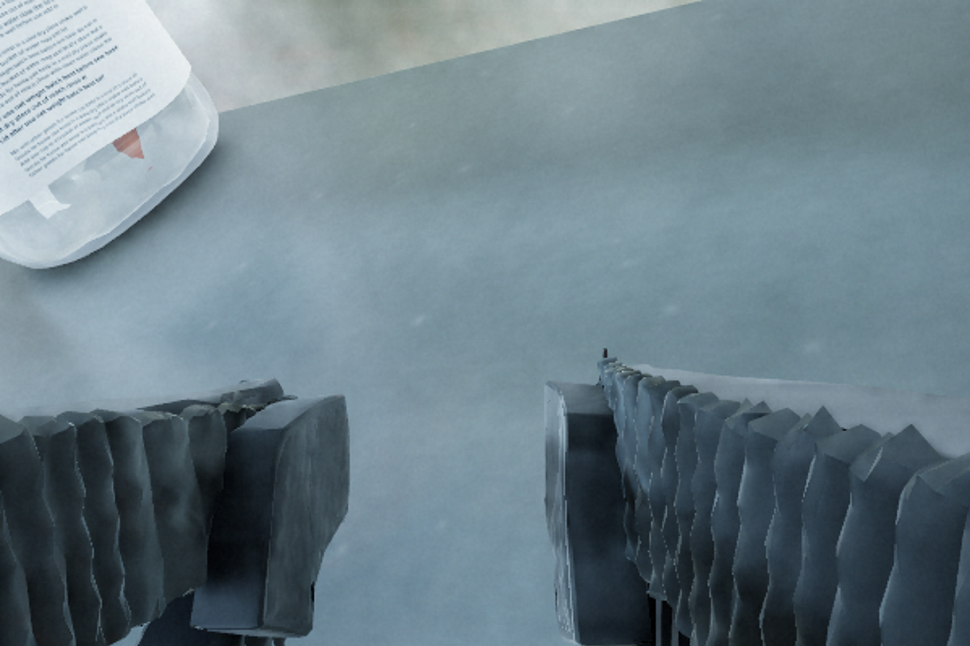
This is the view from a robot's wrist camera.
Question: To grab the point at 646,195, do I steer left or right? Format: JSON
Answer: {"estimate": "right"}

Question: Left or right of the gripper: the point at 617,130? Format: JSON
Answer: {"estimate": "right"}

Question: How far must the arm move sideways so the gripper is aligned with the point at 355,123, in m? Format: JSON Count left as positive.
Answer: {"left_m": 0.070}

